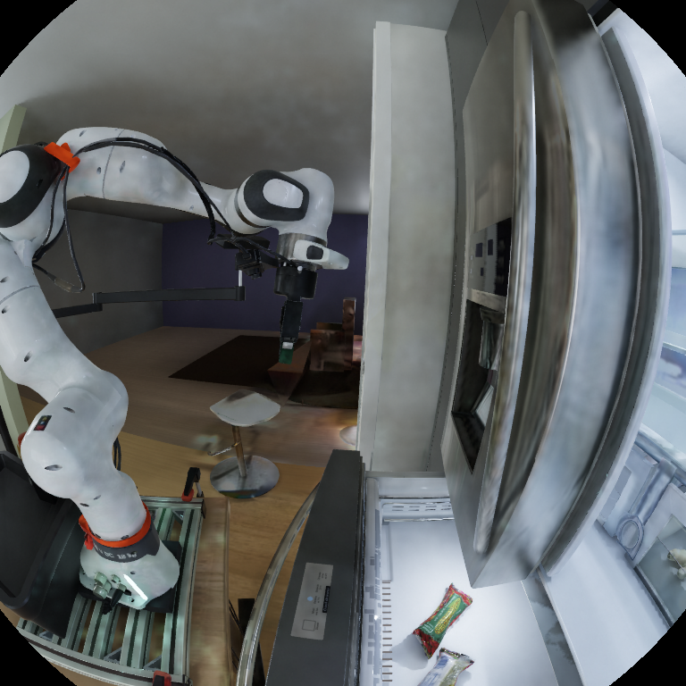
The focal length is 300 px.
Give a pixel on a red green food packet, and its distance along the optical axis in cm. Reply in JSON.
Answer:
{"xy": [461, 602], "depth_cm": 40.1}

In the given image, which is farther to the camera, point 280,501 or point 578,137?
point 280,501

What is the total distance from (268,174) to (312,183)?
3.39 inches

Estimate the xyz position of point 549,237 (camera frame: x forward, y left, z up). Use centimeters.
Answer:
(25.5, -22.3, 11.4)

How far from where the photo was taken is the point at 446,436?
2.289 ft

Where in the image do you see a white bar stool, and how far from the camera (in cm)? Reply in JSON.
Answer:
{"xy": [259, 480], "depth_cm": 174.6}

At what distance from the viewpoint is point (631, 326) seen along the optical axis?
0.219 meters

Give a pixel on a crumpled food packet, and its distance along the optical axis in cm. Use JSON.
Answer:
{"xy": [455, 660], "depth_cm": 27.5}

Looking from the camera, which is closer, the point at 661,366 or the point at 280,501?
the point at 661,366

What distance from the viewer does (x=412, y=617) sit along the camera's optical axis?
0.406m

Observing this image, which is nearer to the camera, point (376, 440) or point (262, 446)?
point (376, 440)

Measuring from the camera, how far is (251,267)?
0.442m

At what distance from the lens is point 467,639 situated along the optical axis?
0.331 meters

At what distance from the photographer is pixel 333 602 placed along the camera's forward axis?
0.337m

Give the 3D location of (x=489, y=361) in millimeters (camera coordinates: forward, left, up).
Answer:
(512, -272, -34)

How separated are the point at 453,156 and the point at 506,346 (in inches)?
40.14

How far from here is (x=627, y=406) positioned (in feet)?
0.741

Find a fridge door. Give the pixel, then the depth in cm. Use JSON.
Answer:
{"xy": [585, 156], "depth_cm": 18.5}

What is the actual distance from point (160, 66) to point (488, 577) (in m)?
2.322

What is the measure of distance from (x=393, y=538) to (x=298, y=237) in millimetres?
713

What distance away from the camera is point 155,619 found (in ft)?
0.993
